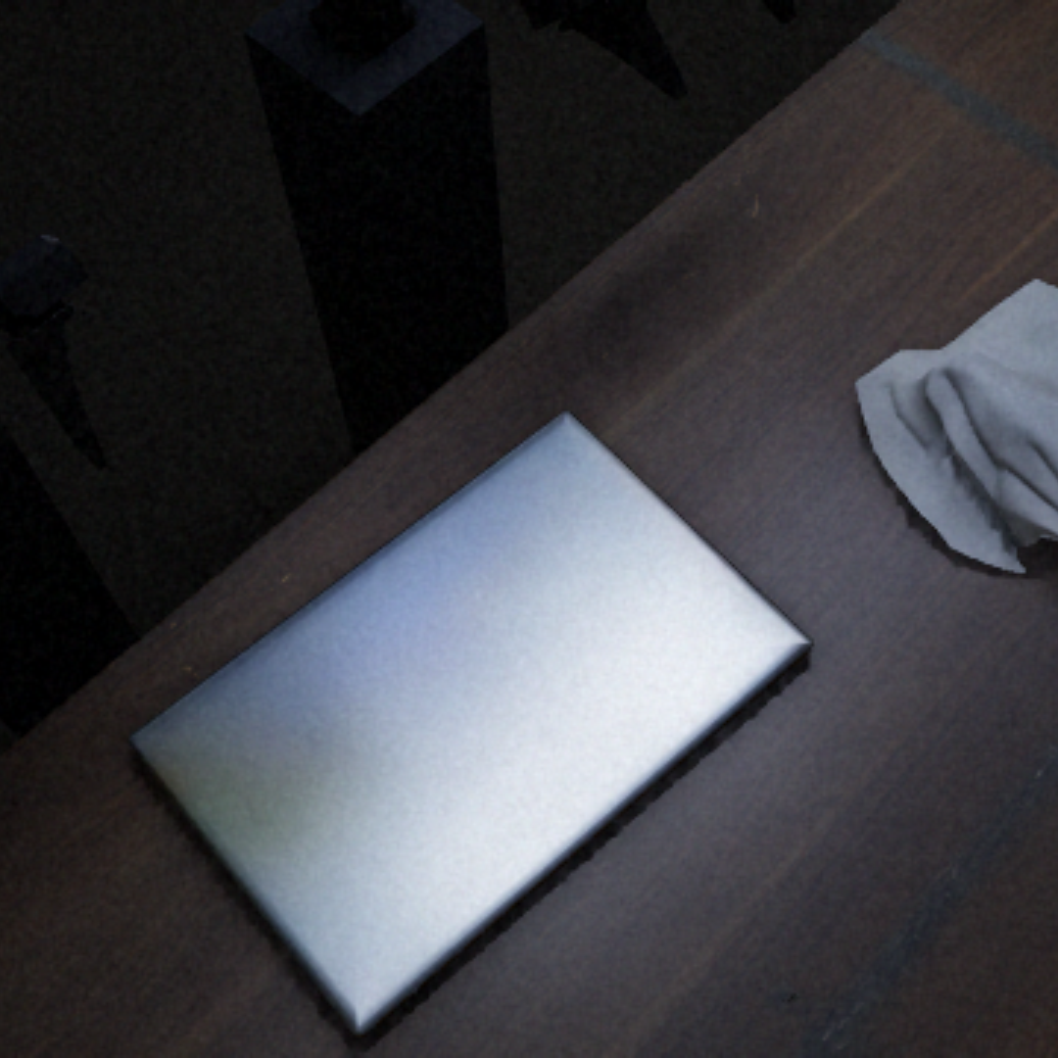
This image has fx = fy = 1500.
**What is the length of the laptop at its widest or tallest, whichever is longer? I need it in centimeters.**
35.9 centimetres.

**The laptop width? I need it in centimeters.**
23.3 centimetres.

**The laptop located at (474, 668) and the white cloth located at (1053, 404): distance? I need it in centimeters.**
40.1 centimetres.

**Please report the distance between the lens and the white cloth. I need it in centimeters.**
95.0 centimetres.

